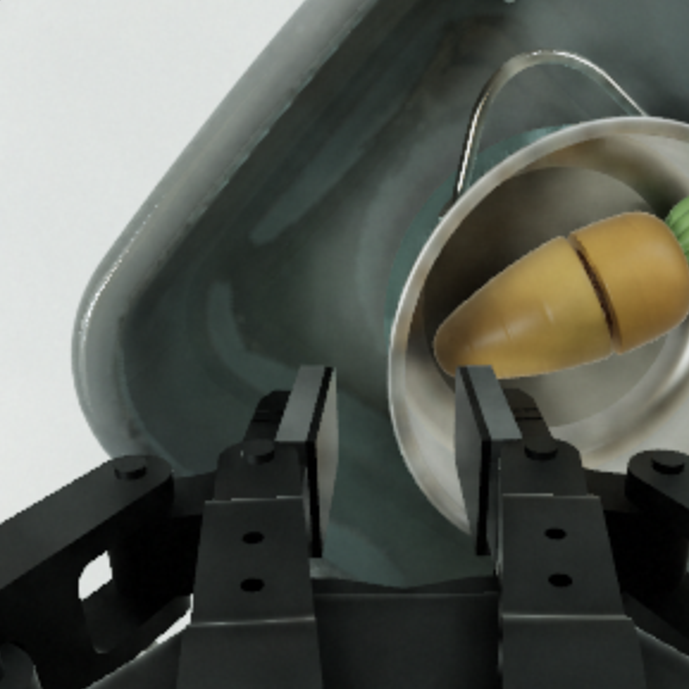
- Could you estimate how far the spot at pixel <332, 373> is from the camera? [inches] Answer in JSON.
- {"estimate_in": 6.0}
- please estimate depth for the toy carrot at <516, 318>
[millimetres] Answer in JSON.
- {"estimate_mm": 204}
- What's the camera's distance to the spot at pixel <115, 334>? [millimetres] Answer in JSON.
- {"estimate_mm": 163}
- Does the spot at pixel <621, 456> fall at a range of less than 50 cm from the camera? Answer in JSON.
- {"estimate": true}
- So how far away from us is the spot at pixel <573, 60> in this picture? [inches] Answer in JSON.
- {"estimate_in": 6.8}
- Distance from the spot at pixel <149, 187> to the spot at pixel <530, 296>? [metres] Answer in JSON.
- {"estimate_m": 0.102}
